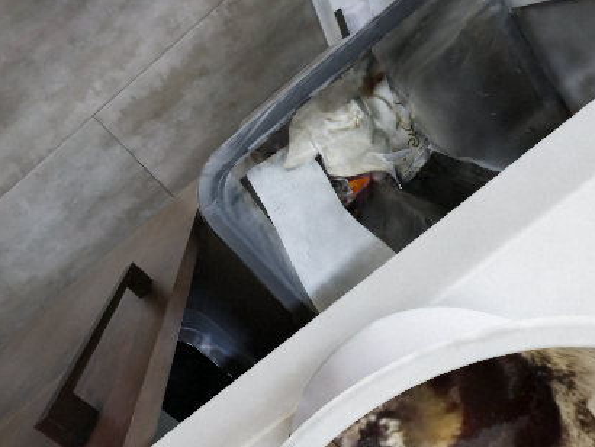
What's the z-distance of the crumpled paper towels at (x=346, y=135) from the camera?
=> That's 60.3 centimetres.
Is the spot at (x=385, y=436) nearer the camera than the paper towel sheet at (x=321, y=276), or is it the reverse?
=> The spot at (x=385, y=436).
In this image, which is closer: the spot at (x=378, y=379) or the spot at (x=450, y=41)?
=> The spot at (x=378, y=379), I think.
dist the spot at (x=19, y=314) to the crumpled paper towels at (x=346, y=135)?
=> Best guess: 96.0 centimetres.
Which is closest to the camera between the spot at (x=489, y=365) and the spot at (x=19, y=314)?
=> That would be the spot at (x=489, y=365).
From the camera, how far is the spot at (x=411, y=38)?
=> Its depth is about 51.6 centimetres.
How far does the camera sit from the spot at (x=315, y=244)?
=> Approximately 60.6 centimetres.
